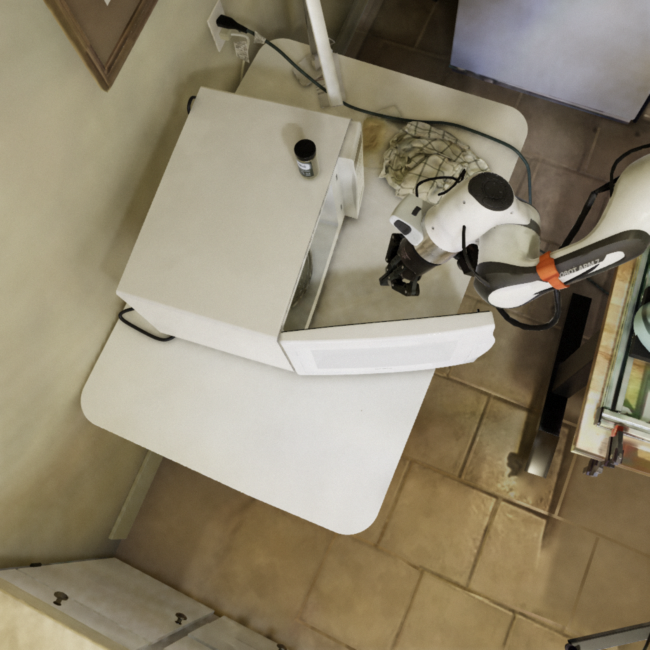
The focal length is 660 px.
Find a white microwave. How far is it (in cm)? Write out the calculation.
Pixel: (254, 230)
Edge pixels: (292, 371), (352, 120)
Apparent span = √((352 − 292)² + (371 − 120)²) = 258 px
Physical span ≈ 56.8 cm
Depth = focal length × physical span ÷ apparent span = 660 × 56.8 ÷ 258 = 145.3 cm
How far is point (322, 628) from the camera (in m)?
2.126
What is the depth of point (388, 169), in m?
1.724
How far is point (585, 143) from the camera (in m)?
2.548
